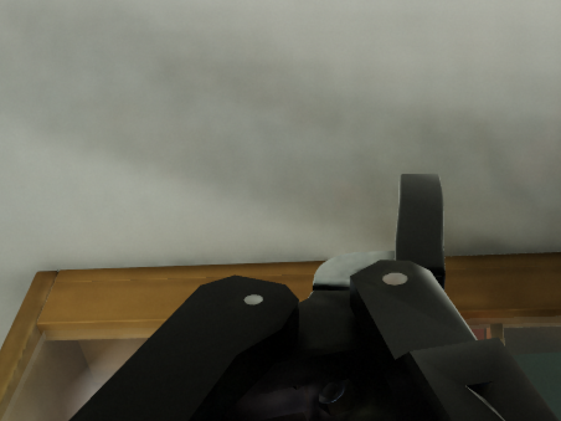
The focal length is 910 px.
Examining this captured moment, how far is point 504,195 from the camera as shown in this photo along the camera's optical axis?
262mm

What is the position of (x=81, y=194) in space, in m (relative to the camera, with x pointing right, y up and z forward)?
(-0.059, 0.005, 0.282)

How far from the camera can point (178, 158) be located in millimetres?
268

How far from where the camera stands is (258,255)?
289mm

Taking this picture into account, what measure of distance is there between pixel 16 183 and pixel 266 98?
3.27 inches

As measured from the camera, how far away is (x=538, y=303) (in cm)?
25.7

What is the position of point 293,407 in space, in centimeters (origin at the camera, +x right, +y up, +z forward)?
(0.2, -2.6, 12.0)

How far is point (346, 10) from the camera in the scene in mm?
231

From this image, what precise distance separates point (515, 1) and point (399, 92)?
4.0cm

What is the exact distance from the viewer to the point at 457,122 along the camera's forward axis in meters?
0.248

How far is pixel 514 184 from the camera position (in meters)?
0.259

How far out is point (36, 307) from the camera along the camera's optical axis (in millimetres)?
290

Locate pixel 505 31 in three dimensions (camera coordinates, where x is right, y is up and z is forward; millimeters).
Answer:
(58, 46, 228)

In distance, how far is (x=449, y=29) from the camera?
0.230 meters
